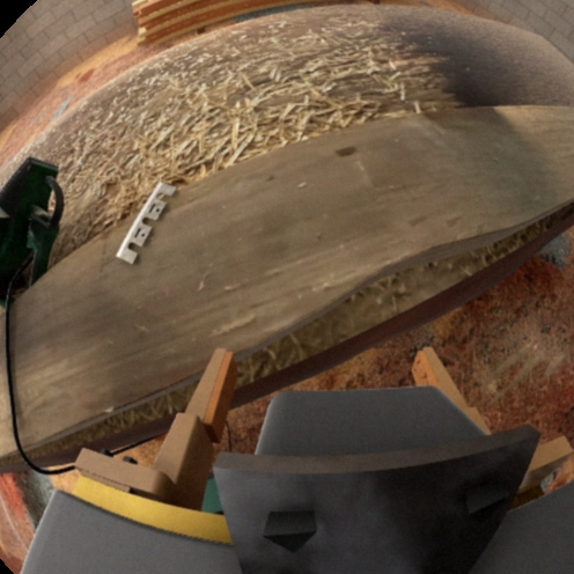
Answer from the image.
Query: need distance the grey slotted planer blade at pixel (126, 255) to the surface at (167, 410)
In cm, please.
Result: 16.4 centimetres.
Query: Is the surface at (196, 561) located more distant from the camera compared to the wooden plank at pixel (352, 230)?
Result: Nope.
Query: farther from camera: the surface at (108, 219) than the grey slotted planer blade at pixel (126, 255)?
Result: Yep.
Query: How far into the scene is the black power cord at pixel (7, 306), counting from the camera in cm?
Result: 22.8 centimetres.
